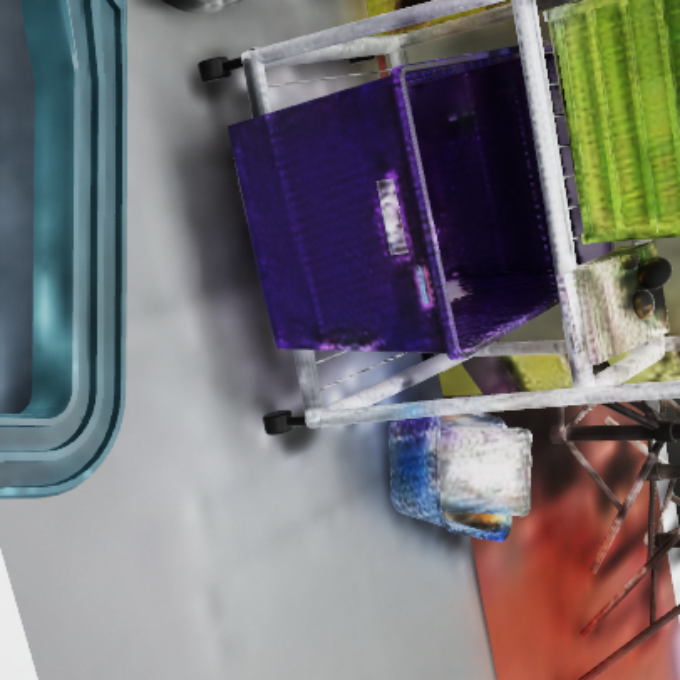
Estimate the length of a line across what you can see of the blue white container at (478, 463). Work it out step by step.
Physical size ≈ 23.0 cm
Edge pixels: (390, 476), (530, 476)
Apparent size = 530 - 390 = 140 px
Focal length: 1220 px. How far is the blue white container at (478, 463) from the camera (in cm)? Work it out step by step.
Depth = focal length * physical size / apparent size = 1220 * 23.0 / 140 = 200.4 cm
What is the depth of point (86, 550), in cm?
151.5
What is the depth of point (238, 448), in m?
1.74
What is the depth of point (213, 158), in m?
1.72
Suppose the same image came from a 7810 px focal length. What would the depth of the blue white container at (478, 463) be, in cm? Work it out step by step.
Depth = focal length * physical size / apparent size = 7810 * 23.0 / 140 = 1283.1 cm
